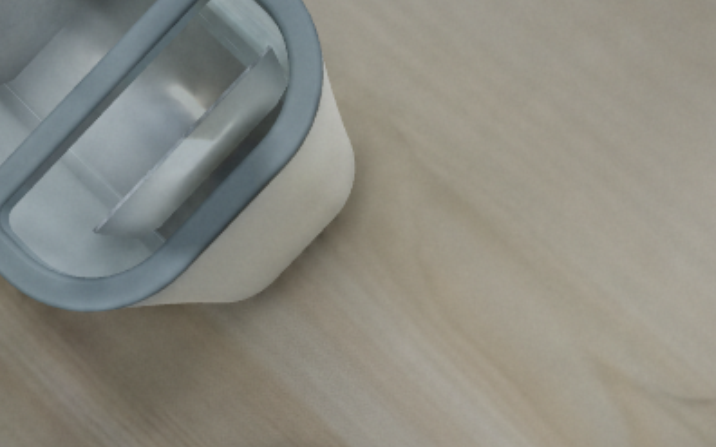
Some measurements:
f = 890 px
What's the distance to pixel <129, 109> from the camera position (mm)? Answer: 282 millimetres
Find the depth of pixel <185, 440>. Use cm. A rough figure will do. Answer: 27 centimetres
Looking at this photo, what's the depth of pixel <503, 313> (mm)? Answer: 269 millimetres
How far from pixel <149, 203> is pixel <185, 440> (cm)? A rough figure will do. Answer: 8 centimetres
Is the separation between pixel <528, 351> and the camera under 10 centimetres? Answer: no
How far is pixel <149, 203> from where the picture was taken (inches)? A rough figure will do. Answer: 10 inches
